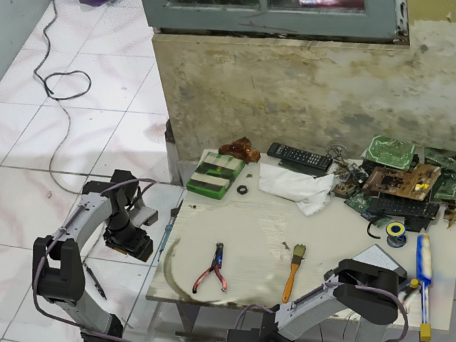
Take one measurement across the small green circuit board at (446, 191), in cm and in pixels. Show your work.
Physical span ≈ 5.3 cm
Endpoints: (445, 203), (448, 183)
Span in pixels = √((448 - 445)² + (203 - 183)²) = 20 px
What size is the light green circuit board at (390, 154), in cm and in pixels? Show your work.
Physical span ≈ 12.7 cm
Endpoints: (367, 148), (412, 160)
Span in pixels = √((412 - 367)² + (160 - 148)²) = 47 px
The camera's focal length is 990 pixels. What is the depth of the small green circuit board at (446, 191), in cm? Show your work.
Distance = focal length · physical span / span in pixels = 990 · 5.3 / 20 = 262.4 cm
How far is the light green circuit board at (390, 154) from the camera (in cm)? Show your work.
Distance = focal length · physical span / span in pixels = 990 · 12.7 / 47 = 267.5 cm
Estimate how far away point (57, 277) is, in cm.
202.2
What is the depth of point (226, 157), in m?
2.77
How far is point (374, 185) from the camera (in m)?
2.56
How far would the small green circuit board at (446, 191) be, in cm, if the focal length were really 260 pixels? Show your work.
Distance = focal length · physical span / span in pixels = 260 · 5.3 / 20 = 68.9 cm
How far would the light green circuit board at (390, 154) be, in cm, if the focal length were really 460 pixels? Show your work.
Distance = focal length · physical span / span in pixels = 460 · 12.7 / 47 = 124.3 cm
